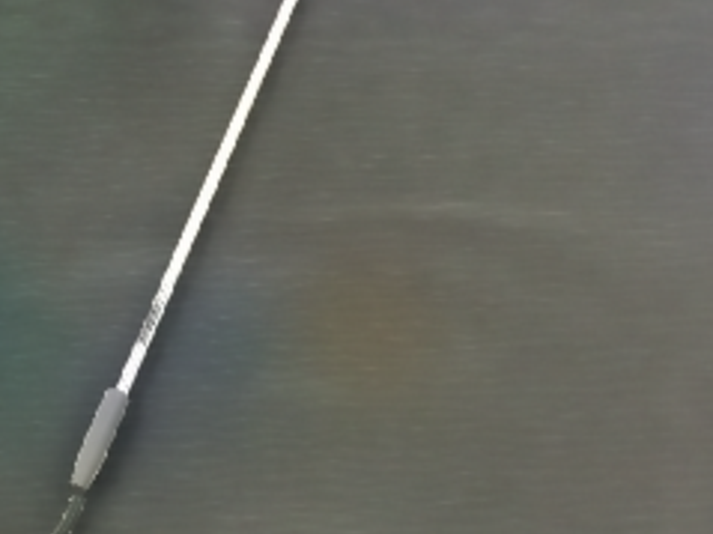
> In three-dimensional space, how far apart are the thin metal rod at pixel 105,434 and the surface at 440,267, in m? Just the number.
0.107
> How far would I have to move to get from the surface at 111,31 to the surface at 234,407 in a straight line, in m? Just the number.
0.148
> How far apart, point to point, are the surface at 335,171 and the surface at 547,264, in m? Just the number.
0.063
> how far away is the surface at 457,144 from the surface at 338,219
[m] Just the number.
0.045
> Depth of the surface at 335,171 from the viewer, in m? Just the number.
0.862
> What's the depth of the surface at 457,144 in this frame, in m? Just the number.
0.873
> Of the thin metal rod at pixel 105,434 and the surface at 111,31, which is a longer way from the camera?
surface at 111,31
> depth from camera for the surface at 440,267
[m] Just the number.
0.837
